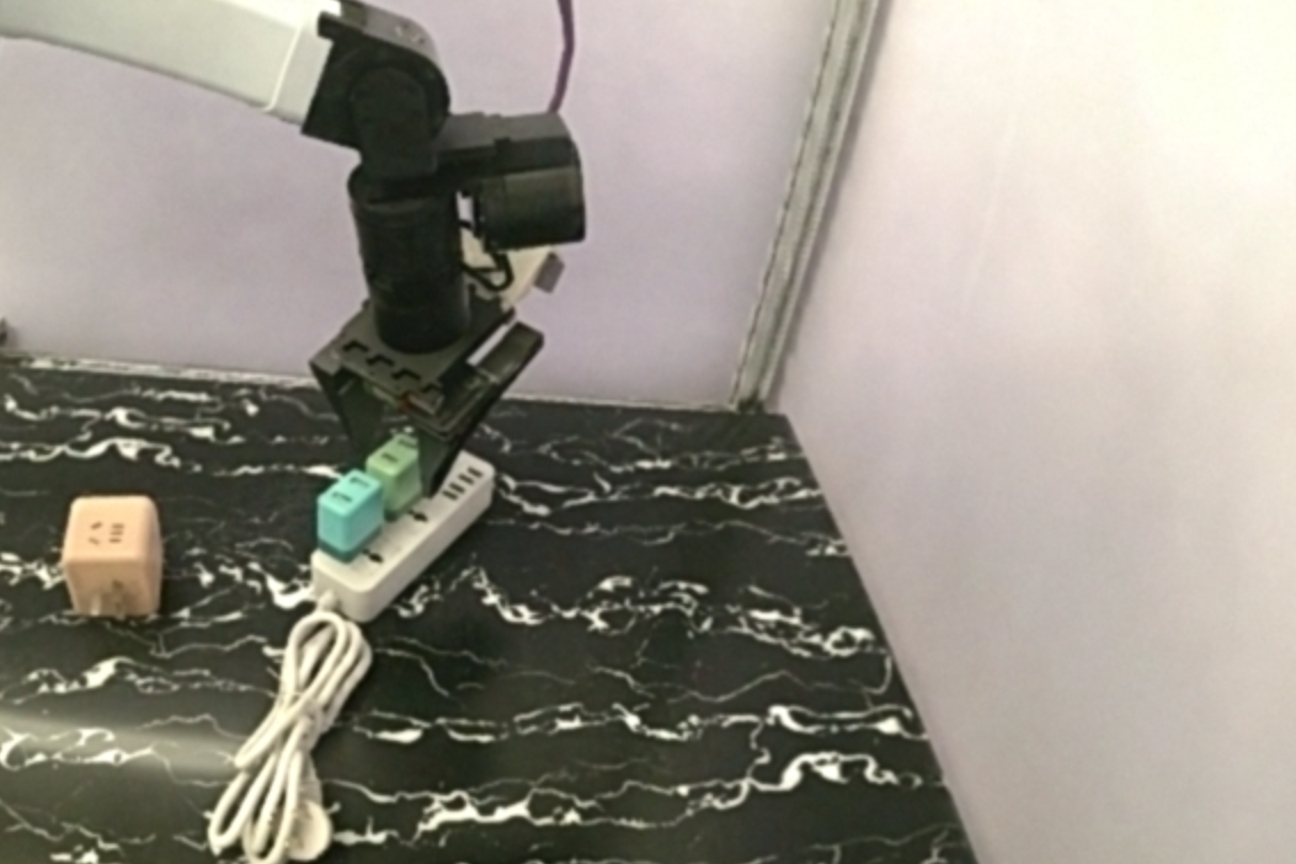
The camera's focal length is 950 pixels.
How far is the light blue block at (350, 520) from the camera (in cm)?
60.5
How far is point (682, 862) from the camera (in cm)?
46.8
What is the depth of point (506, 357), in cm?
56.8
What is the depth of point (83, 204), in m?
0.76
